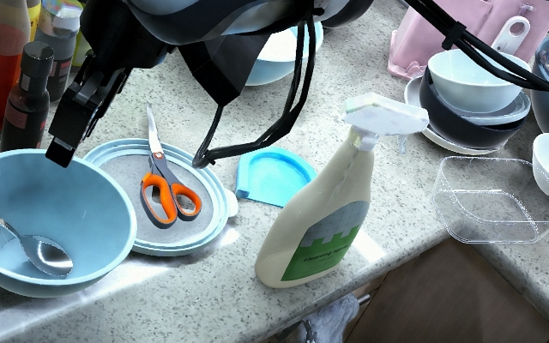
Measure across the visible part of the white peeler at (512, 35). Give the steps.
Actual span ≈ 3.9 cm
Edges: (501, 28), (521, 41)
Apparent span = √((521 - 501)² + (41 - 28)²) = 24 px
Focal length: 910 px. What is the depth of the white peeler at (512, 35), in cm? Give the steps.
Distance from the camera = focal length · actual span / apparent span = 910 · 3.9 / 24 = 147.9 cm
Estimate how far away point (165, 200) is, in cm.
107.7
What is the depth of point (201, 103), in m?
1.259
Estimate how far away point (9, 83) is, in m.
1.025
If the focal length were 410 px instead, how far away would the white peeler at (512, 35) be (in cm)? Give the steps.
Distance from the camera = focal length · actual span / apparent span = 410 · 3.9 / 24 = 66.6 cm
